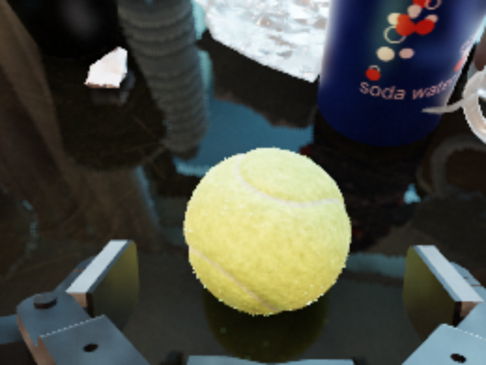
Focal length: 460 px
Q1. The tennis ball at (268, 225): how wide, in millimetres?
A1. 56

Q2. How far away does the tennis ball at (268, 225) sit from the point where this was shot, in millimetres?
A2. 144

